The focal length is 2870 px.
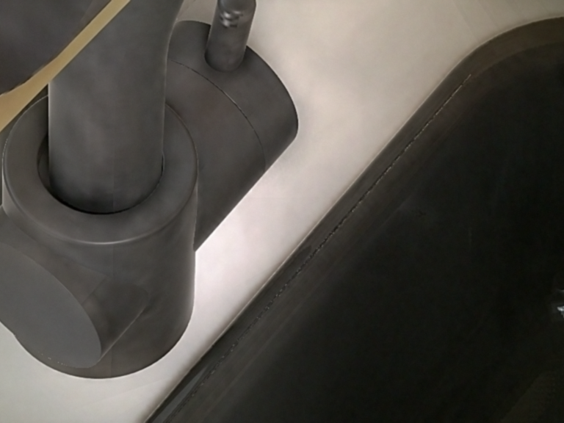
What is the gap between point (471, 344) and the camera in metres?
0.612

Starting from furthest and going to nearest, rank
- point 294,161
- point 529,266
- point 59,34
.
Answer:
point 529,266 > point 294,161 > point 59,34

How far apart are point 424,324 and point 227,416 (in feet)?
0.231

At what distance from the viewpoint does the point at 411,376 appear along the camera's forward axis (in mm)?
600

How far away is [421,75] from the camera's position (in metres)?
0.583

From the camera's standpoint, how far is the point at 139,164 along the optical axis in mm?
497

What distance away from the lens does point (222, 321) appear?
55.0 cm

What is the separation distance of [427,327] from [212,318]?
6.4 centimetres

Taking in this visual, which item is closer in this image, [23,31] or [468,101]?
[23,31]

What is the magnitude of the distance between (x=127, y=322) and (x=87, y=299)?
14mm

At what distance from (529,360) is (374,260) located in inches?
2.65

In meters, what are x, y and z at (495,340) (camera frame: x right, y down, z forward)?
(0.046, 0.028, 0.616)

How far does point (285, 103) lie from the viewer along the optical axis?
1.760 ft

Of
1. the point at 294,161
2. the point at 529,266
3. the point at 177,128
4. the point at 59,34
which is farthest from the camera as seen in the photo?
the point at 529,266

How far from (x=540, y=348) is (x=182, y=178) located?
13.6 cm

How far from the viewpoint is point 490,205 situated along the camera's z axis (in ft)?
1.960

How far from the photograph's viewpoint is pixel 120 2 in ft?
0.887

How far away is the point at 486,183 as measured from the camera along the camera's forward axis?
0.592 metres

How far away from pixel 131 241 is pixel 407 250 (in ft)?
0.290

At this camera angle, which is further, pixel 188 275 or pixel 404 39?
pixel 404 39

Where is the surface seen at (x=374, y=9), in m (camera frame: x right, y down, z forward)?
(0.019, -0.042, 0.592)

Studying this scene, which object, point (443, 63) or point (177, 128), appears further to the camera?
point (443, 63)

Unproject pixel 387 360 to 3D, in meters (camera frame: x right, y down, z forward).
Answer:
(0.022, 0.030, 0.588)
